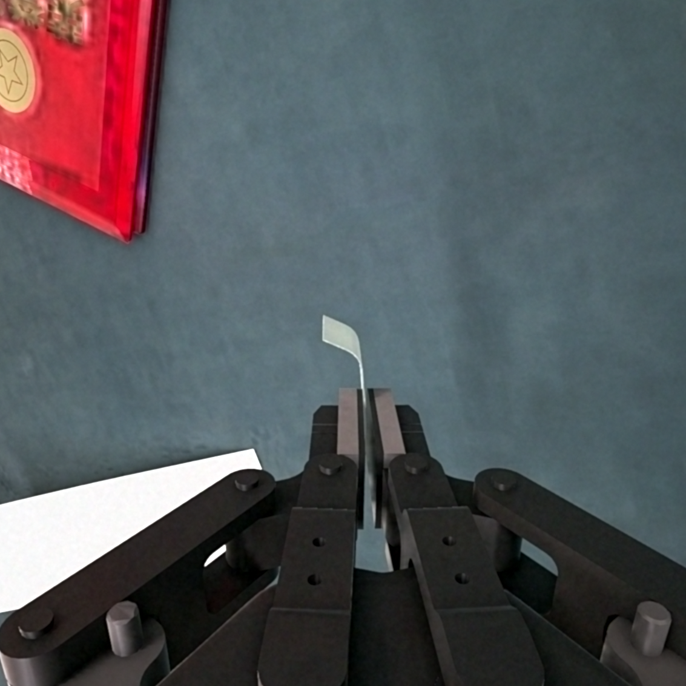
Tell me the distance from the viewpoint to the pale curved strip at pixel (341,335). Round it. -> Roughly 17 cm.
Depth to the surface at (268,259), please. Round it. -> Roughly 27 cm from the viewpoint.
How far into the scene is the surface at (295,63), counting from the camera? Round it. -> About 23 cm.
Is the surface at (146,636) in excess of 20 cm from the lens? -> No.
